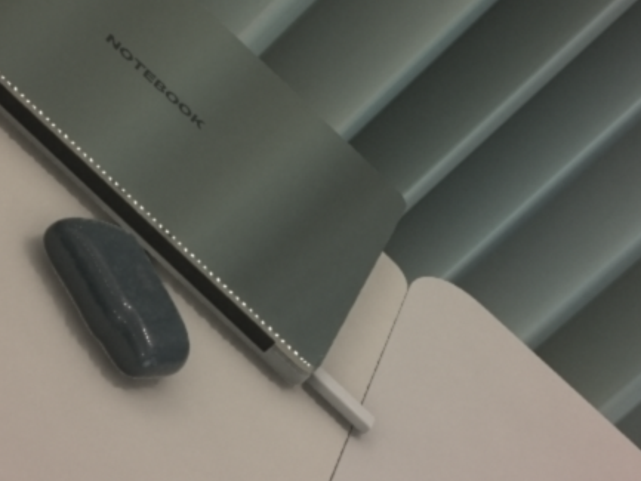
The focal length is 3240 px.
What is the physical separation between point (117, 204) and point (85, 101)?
0.192 feet

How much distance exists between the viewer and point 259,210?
159.9 cm

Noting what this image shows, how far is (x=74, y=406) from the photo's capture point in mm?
1415

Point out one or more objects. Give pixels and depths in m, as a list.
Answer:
- laptop usb plug (348, 409): 1.556 m
- dark grey small block (138, 299): 1.457 m
- grey laptop (179, 95): 1.618 m

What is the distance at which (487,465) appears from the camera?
5.357 feet

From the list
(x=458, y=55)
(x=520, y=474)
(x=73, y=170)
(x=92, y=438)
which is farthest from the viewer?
(x=458, y=55)

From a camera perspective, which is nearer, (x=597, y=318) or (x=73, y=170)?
(x=73, y=170)

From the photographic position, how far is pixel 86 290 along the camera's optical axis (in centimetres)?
145.2

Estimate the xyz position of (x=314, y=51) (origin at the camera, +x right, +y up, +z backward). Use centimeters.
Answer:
(-0.6, 19.6, -334.7)

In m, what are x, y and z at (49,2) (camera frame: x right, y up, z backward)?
(-0.133, 0.117, -1.588)

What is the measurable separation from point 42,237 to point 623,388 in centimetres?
195.1

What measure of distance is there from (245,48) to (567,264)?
5.496 feet

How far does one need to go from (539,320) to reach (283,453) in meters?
1.873

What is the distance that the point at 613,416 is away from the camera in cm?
343.9

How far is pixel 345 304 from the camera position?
1.599m

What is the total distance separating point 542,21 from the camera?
10.632ft

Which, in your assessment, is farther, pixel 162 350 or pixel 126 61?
pixel 126 61

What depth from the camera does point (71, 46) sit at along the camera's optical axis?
1575 mm
